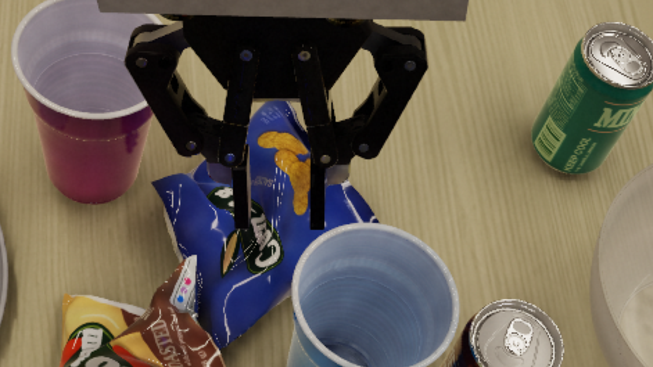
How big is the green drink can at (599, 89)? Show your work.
Physical size ≈ 11.0 cm
Opposite edges: (549, 165), (639, 30)
Apparent size = √((639 - 549)² + (165 - 30)²) = 162 px
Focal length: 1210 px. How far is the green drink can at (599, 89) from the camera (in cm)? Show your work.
Depth = focal length × physical size / apparent size = 1210 × 11.0 / 162 = 82.2 cm
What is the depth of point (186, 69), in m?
0.843
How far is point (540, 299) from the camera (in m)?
0.804
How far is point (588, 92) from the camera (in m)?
0.779
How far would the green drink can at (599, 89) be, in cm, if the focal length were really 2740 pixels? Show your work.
Depth = focal length × physical size / apparent size = 2740 × 11.0 / 162 = 186.0 cm
